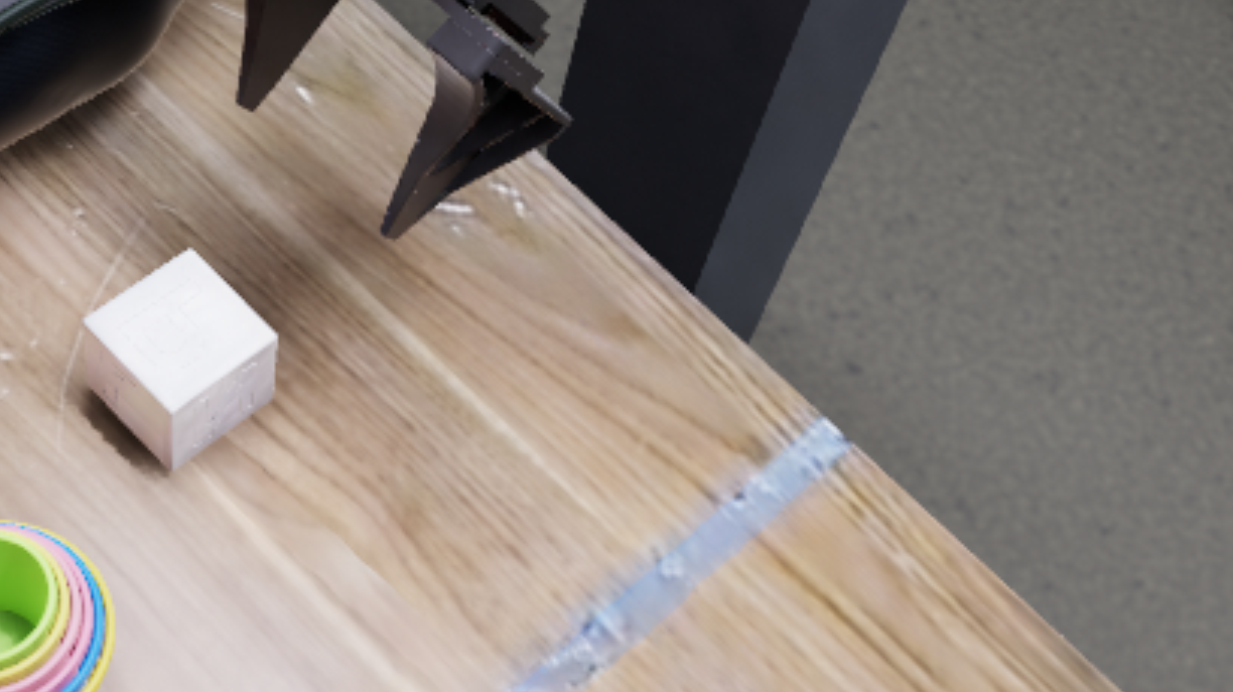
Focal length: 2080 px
* **width of the white block at pixel x=182, y=358:** 7cm
* **sensor-to-white block at pixel x=182, y=358 distance:** 79cm
